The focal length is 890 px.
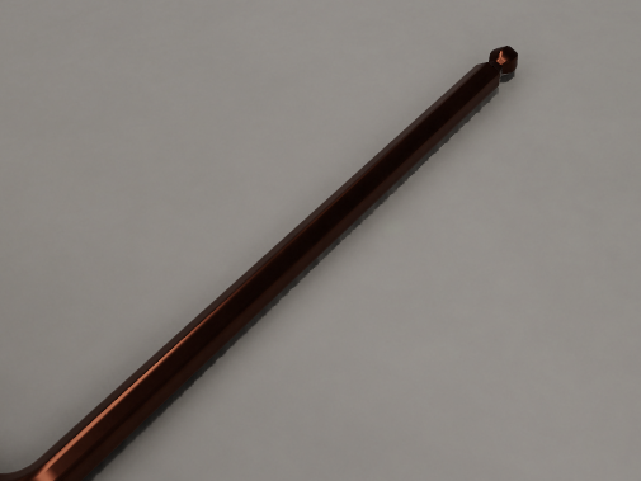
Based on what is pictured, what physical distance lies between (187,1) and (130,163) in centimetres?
6.8

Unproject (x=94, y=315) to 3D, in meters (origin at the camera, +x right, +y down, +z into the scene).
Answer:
(-0.040, 0.013, 0.158)

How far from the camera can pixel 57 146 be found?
0.195 metres

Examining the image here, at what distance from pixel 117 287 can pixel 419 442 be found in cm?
6.3

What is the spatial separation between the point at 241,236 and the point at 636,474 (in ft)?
0.263

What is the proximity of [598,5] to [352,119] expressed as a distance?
0.239ft

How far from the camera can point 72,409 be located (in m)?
0.143

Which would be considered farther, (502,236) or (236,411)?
(502,236)

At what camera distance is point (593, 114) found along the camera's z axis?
0.186 m

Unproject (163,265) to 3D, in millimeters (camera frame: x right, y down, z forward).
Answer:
(-29, 5, 165)

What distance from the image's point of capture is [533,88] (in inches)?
7.68

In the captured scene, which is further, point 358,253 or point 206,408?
point 358,253

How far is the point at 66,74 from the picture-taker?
0.710ft

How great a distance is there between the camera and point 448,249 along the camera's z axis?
0.162 meters

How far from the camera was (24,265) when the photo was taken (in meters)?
0.168

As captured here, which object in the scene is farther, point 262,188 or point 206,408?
point 262,188

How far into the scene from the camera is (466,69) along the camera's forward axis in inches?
7.98
